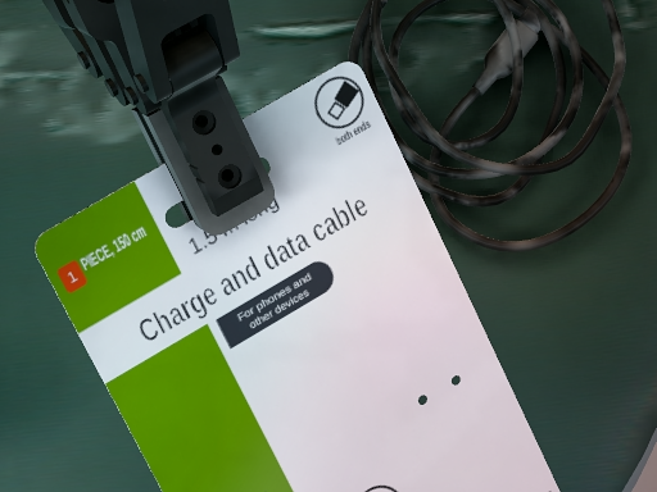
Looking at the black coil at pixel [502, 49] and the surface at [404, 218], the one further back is the black coil at pixel [502, 49].
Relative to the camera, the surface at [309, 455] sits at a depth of 65.3 cm.
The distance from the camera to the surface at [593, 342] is 78.6 cm.
